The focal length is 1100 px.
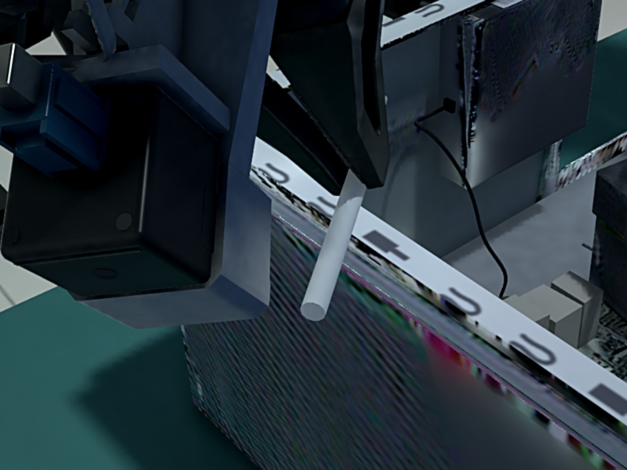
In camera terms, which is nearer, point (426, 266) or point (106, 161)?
point (106, 161)

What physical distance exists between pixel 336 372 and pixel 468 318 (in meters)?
0.079

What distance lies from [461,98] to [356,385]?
189mm

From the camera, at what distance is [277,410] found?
1.499 ft

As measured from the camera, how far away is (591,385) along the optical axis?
0.310m

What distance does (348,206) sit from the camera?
0.975 ft

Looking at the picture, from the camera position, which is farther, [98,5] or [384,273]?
[384,273]

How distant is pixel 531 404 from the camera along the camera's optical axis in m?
0.312

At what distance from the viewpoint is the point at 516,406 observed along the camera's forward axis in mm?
317

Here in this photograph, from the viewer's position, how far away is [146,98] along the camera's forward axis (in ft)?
0.606

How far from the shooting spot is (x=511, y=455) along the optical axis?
33.0 cm

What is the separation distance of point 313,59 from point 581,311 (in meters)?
0.307

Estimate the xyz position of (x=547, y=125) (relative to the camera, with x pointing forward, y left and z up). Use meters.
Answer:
(0.571, -0.121, 0.057)

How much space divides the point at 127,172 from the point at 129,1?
4.0 cm

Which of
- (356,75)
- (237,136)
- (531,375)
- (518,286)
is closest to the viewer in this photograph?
(237,136)

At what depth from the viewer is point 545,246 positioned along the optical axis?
612 mm

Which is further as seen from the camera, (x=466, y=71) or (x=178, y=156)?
(x=466, y=71)

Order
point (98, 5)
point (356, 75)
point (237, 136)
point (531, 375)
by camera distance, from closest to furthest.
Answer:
point (98, 5)
point (237, 136)
point (356, 75)
point (531, 375)

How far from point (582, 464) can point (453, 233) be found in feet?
1.009

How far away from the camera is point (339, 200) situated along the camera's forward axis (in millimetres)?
301

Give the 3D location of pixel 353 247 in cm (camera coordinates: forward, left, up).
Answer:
(37.2, -1.4, -0.4)

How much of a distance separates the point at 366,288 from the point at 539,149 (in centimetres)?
24.9

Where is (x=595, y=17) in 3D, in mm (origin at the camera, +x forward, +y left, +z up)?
(554, -142, 110)
